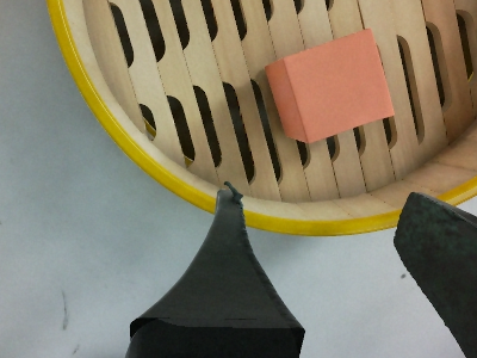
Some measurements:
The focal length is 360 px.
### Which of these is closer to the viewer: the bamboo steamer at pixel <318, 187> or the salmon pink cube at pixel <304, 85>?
the salmon pink cube

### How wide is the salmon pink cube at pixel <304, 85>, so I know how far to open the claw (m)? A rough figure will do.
0.05 meters

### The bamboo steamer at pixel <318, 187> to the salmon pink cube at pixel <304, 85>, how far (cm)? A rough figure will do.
6 centimeters

